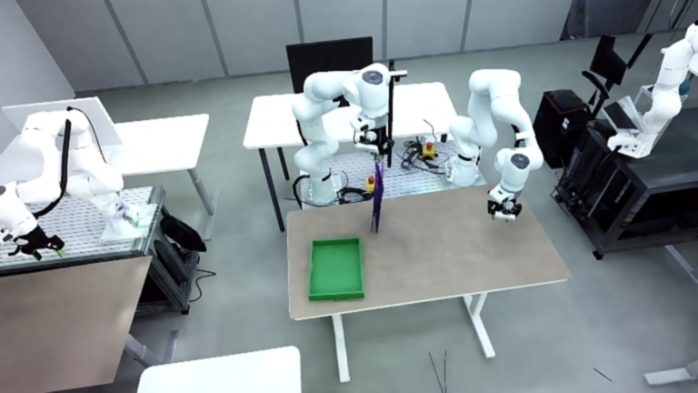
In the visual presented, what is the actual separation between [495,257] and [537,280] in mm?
186

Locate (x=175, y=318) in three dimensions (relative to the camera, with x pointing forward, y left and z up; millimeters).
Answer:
(2524, 1154, -815)

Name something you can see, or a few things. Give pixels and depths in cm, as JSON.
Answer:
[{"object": "black bag", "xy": [196, 243], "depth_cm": 237.3}, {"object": "green tray", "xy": [332, 271], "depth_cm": 168.4}, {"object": "polo shirt", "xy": [378, 173], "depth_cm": 152.3}]

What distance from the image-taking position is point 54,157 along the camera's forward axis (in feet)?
4.891

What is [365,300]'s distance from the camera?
1580mm

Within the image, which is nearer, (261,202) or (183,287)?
(183,287)

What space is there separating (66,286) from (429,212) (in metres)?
1.813

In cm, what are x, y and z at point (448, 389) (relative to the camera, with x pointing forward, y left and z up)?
(212.2, -55.8, -108.3)

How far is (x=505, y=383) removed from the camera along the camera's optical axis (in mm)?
2127

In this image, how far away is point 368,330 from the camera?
2.388m

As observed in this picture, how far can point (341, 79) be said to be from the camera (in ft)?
4.775

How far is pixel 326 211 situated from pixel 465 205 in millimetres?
707

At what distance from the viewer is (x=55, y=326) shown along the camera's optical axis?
5.561 feet

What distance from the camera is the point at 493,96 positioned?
1599 millimetres

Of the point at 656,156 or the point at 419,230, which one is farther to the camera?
the point at 656,156

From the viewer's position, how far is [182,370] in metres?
1.424

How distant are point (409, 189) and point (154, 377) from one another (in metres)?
1.520

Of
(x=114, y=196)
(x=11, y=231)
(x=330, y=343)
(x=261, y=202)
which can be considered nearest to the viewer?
(x=11, y=231)
